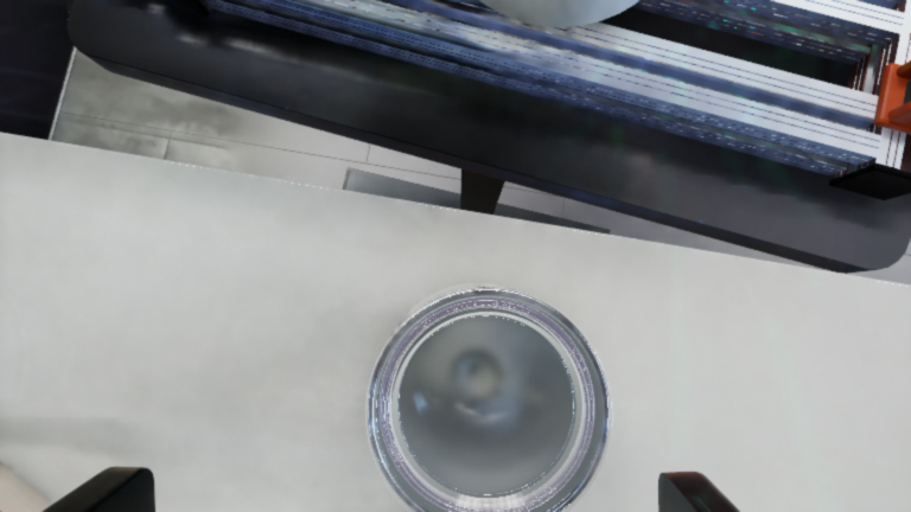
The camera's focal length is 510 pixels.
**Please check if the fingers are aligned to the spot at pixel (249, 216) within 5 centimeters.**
no

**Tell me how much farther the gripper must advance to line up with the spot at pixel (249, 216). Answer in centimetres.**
Something like 18.8 centimeters.

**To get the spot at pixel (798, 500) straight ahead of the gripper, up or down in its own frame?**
Go down.

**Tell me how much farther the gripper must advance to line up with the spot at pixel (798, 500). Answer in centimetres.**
Still 16.2 centimeters.

